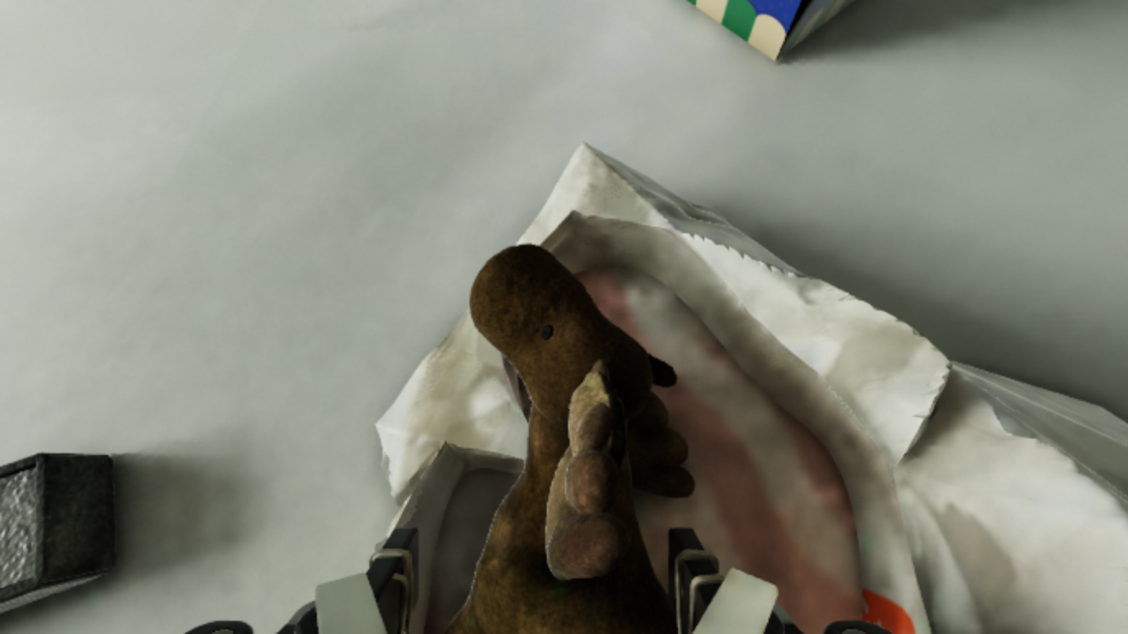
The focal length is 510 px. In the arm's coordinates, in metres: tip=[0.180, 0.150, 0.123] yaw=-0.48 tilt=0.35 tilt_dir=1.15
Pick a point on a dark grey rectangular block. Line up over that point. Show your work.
Dark grey rectangular block: pixel (63, 505)
Spot straight below the gripper: (551, 529)
Gap right in the image: about -0.185 m
Gap up in the image: about 0.009 m
Image right, in the arm's axes = (cos(yaw), sin(yaw)) = (cos(-0.48), sin(-0.48)) = (0.887, -0.462)
Image up, in the arm's axes = (-sin(yaw), cos(yaw)) = (0.462, 0.887)
Move = gap right * image right + gap up * image up = -0.185 * (0.887, -0.462) + 0.009 * (0.462, 0.887) = (-0.160, 0.093) m
Goal = tip + move = (0.180, 0.150) + (-0.160, 0.093) = (0.020, 0.243) m
Length of the move = sqrt((-0.160)^2 + 0.093^2) = 0.185 m
Lined up before moving (within 0.02 m)? 0.185 >= 0.02, so no
